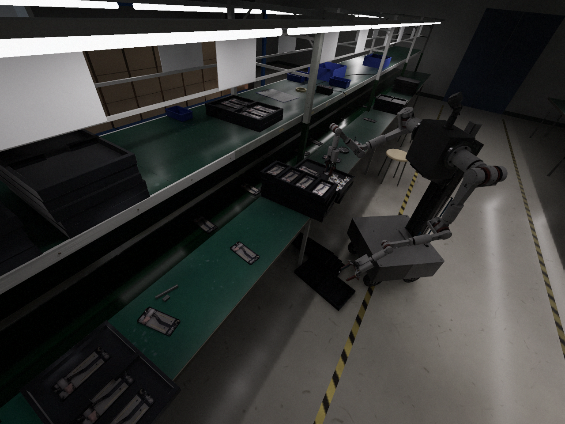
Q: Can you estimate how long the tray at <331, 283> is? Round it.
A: 49 centimetres
